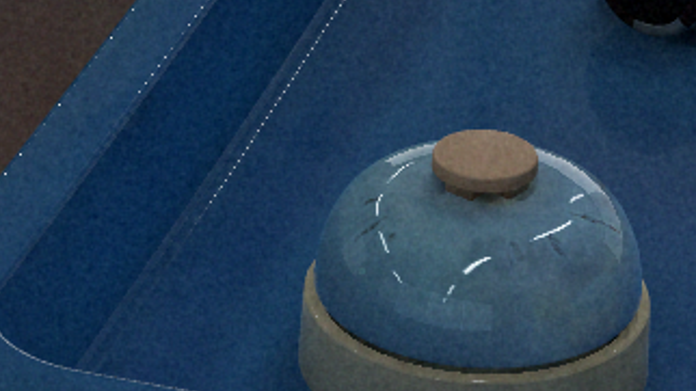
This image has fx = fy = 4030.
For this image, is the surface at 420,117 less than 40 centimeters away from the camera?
No

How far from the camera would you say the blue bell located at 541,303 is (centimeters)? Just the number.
73.1

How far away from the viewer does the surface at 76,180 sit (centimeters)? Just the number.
77.0

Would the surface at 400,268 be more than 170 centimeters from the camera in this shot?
No

